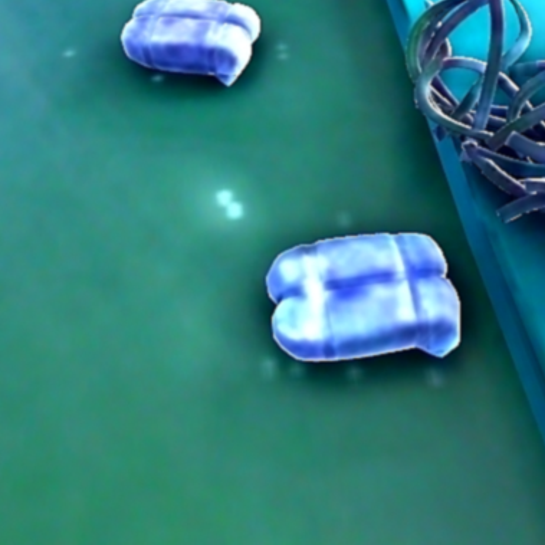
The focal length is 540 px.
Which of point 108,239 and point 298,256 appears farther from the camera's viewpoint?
point 108,239

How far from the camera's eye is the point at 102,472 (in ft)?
0.444

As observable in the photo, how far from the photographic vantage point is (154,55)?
0.680 feet

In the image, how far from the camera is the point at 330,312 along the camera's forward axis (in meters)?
0.138

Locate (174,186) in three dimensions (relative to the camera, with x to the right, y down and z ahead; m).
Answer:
(-0.033, -0.029, 0.185)

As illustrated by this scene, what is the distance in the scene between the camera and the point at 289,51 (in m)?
0.221

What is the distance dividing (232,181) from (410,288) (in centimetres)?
7.5

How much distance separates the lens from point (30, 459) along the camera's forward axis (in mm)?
139

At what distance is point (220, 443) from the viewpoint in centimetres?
13.7

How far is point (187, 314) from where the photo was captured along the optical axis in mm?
158

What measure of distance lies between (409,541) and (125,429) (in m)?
0.075

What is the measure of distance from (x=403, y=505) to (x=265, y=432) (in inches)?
1.49

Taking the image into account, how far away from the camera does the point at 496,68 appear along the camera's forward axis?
0.521ft

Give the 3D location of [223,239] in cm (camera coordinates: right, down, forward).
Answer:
(-1.5, -1.0, 17.2)

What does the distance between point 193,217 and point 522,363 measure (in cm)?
10.7

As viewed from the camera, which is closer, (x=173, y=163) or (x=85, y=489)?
(x=85, y=489)

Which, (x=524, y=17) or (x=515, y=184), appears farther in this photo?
(x=524, y=17)
